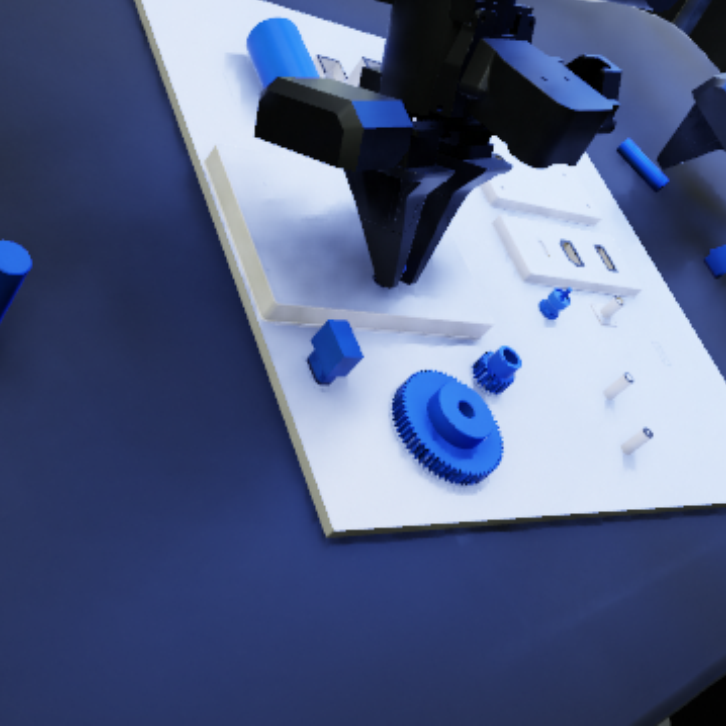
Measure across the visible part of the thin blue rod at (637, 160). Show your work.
Physical size ≈ 5.0 cm
Endpoints: (620, 144), (663, 186)
Size in pixels = sqrt((663 - 620)^2 + (186 - 144)^2) = 60 px
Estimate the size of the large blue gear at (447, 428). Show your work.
Physical size ≈ 6.2 cm
Endpoints: (402, 383), (492, 473)
Size in pixels = sqrt((492 - 402)^2 + (473 - 383)^2) = 127 px
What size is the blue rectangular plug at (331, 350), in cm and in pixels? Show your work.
Physical size ≈ 2.4 cm
Endpoints: (321, 327), (342, 375)
Size in pixels = sqrt((342 - 321)^2 + (375 - 327)^2) = 52 px
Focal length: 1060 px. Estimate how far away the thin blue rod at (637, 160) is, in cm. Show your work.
Distance from the camera = focal length * physical size / size in pixels = 1060 * 5.0 / 60 = 88.3 cm
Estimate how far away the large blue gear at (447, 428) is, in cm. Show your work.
Distance from the camera = focal length * physical size / size in pixels = 1060 * 6.2 / 127 = 51.7 cm
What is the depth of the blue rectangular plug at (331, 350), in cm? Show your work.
Distance from the camera = focal length * physical size / size in pixels = 1060 * 2.4 / 52 = 48.9 cm
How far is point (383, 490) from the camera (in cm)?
48.1
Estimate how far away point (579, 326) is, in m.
0.670
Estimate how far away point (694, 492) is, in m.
0.627
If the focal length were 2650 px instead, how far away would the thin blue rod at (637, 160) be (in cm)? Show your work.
Distance from the camera = focal length * physical size / size in pixels = 2650 * 5.0 / 60 = 220.8 cm
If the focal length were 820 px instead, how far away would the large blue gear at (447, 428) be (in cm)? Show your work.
Distance from the camera = focal length * physical size / size in pixels = 820 * 6.2 / 127 = 40.0 cm
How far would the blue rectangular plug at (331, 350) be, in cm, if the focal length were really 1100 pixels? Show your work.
Distance from the camera = focal length * physical size / size in pixels = 1100 * 2.4 / 52 = 50.8 cm
